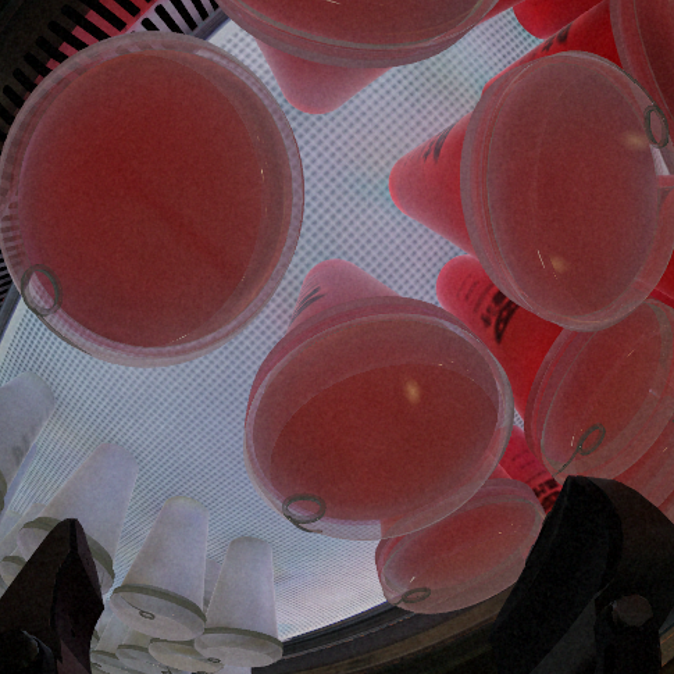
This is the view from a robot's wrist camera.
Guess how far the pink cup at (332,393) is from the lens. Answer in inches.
About 3.6 inches.
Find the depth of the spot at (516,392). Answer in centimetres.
About 15.6 centimetres.
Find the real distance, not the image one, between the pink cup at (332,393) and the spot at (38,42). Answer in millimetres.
About 243 millimetres.
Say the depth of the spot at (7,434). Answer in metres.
About 0.207 metres.
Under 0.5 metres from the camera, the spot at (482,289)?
Yes.
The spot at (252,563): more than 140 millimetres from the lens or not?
Yes.
